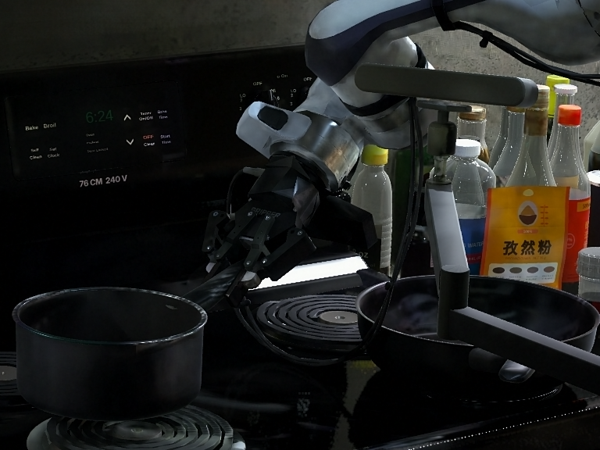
what depth is the tall glass bottle near x=531, y=170 at
I need it in metres.
approx. 3.08 meters
what depth is the spot at pixel x=310, y=366 at
I need it in metres.
approx. 2.69 meters
what depth is the saucepan near x=63, y=369 at
I need it in metres.
approx. 2.37 meters
what depth is the spot at pixel x=480, y=232 at
I need it in metres.
approx. 3.09 meters
what depth is the spot at pixel x=486, y=5 at
I need it in metres.
approx. 2.47 meters
